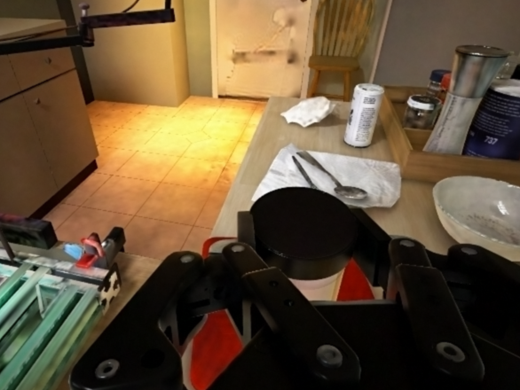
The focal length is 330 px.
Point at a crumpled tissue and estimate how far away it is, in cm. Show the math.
Pixel: (324, 106)
Edges: (286, 119), (333, 103)
Span in the image = sqrt((333 - 286)**2 + (119 - 103)**2) = 50 px
True span ~ 10.5 cm
Distance = focal length * true span / span in the image = 330 * 10.5 / 50 = 69.3 cm
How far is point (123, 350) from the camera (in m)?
0.077
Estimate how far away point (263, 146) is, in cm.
64.6
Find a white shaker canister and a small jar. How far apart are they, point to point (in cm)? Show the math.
White shaker canister: at (363, 126), depth ~ 61.5 cm
Small jar: at (420, 110), depth ~ 58.5 cm
Offset in the image plane ~ 9.2 cm
Depth offset = 61.5 - 58.5 = 3.0 cm
Total distance = sqrt(offset in the image plane**2 + depth offset**2) = sqrt(9.2**2 + 3.0**2) = 9.7 cm
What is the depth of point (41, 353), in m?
0.326
